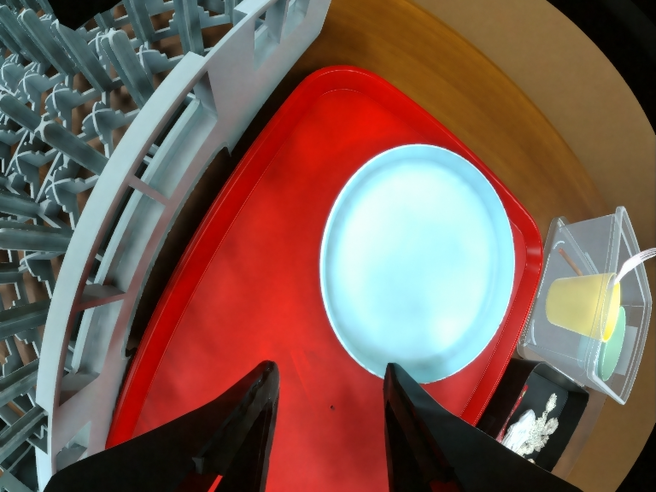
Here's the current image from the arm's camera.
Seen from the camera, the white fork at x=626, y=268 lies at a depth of 18.9 centimeters.
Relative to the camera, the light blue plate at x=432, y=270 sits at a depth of 21.8 centimeters.
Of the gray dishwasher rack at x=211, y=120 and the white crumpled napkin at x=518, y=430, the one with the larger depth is the white crumpled napkin.
